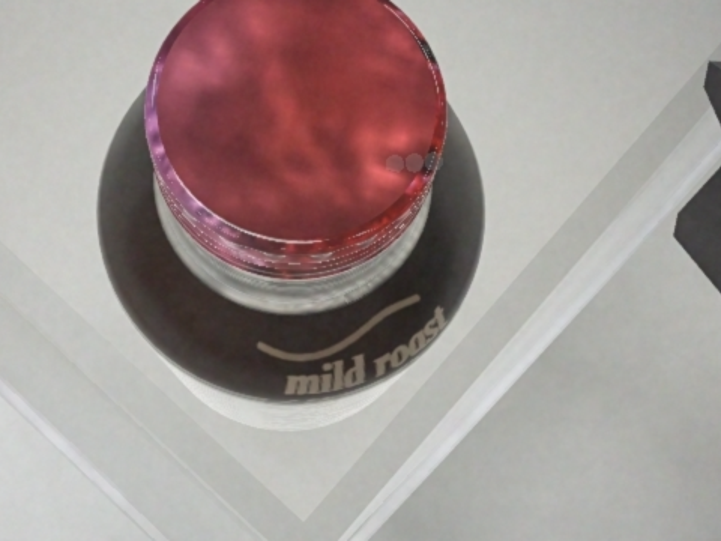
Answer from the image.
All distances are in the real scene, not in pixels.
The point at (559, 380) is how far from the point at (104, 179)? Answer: 0.140 m
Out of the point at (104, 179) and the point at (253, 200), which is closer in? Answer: The point at (253, 200)
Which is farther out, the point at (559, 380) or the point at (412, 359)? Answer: The point at (559, 380)
